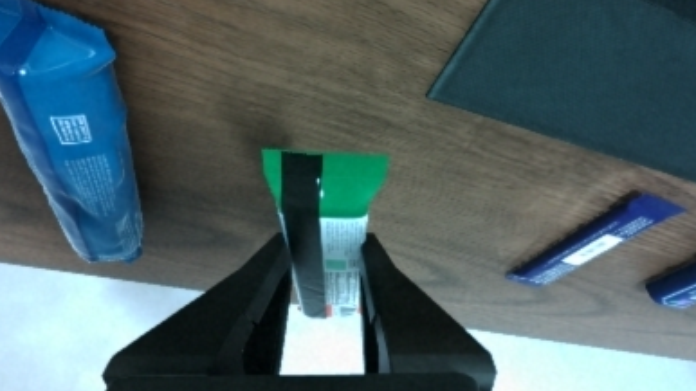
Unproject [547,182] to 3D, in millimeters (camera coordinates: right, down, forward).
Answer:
(125, -10, 237)

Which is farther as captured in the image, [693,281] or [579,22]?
[693,281]

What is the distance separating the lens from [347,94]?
0.595ft

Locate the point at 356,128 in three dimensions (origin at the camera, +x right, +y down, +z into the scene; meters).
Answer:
(0.005, -0.037, 0.200)

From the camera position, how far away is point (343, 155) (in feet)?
0.363

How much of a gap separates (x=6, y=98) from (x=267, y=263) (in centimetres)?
11.7

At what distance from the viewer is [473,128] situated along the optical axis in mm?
200

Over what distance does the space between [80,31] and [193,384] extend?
125 millimetres

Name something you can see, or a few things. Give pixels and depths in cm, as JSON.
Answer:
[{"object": "blue cookie pack", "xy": [69, 119], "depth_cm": 14.8}, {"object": "small blue candy pack", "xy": [691, 276], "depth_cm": 31.6}]

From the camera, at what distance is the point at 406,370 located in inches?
3.01

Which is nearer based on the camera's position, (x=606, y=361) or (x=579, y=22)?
(x=579, y=22)

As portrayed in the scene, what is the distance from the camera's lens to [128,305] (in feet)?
1.209

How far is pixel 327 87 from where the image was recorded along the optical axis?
0.178 meters

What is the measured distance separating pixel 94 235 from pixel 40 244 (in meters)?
0.129

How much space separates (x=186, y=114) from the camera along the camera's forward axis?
0.192m

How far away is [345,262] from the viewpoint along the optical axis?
149 mm

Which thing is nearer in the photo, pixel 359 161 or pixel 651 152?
pixel 359 161

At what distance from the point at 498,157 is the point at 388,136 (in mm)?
67
